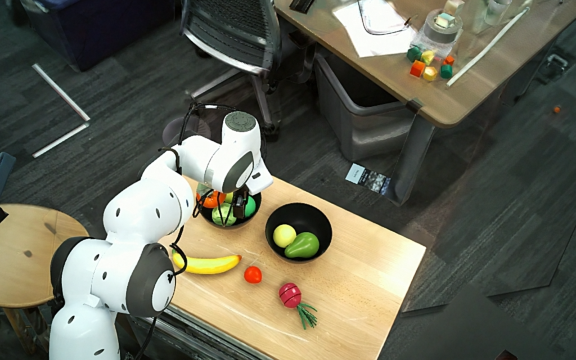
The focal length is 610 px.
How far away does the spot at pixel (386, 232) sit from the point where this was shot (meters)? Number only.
1.6

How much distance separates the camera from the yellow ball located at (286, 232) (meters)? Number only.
1.5

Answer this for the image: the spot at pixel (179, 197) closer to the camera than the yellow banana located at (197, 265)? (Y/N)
Y

